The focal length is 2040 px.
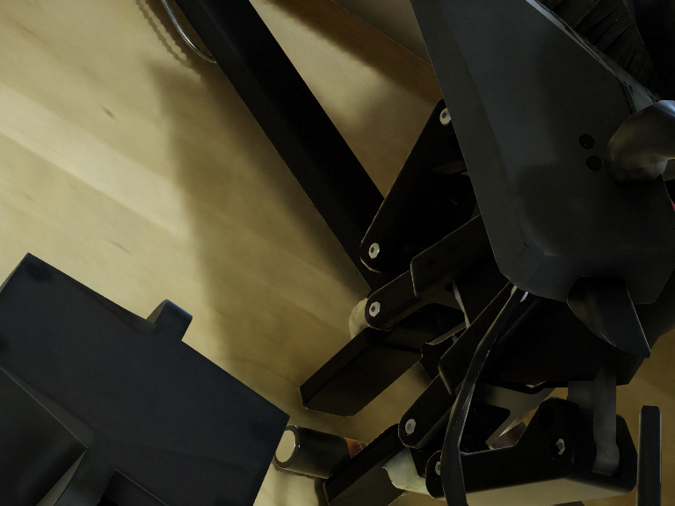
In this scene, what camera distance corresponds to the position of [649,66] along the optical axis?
1.667 ft

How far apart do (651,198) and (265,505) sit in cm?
20.1

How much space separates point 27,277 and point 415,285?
0.398ft

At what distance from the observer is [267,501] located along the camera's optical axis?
61.5cm

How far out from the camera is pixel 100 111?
0.683 meters

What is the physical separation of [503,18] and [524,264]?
71 mm

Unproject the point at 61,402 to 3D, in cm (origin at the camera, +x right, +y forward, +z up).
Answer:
(-7.0, 51.8, -3.8)

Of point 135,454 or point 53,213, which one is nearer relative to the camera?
point 135,454

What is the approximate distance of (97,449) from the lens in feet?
1.690

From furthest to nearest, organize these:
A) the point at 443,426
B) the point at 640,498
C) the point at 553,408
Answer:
the point at 443,426 > the point at 553,408 > the point at 640,498

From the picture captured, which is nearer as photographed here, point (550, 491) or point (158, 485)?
point (158, 485)

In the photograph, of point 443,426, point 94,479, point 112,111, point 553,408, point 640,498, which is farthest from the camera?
point 112,111

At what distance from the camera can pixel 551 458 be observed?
1.796 feet

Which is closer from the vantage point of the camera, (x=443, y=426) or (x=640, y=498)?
(x=640, y=498)

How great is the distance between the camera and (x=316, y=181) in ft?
2.308

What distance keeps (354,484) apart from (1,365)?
142 millimetres

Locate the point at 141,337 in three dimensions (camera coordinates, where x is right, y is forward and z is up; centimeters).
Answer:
(-5.3, 55.3, -2.3)

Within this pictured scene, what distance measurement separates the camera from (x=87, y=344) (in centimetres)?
53.8

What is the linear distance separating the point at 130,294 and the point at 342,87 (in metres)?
0.185

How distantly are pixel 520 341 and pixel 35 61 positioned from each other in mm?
206

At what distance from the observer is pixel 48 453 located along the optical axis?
0.520 metres

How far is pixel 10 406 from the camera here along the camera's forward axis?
1.699ft

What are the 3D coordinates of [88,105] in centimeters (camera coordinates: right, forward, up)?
(-8.3, 68.1, 4.9)
